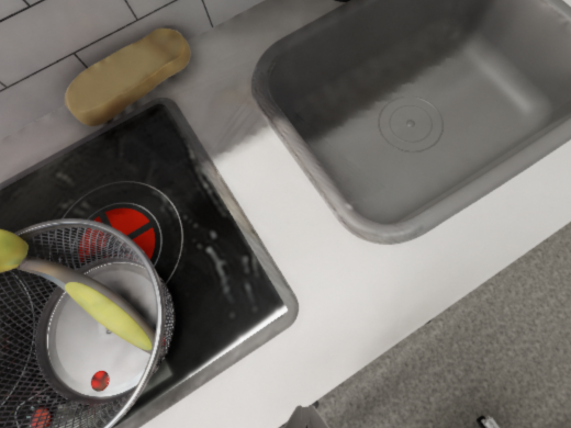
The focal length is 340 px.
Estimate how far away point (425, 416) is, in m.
0.782
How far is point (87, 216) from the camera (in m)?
0.233
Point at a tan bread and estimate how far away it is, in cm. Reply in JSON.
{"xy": [102, 79], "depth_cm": 24.1}
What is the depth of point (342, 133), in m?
0.319
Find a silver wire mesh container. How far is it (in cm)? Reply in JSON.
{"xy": [71, 357], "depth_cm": 20.4}
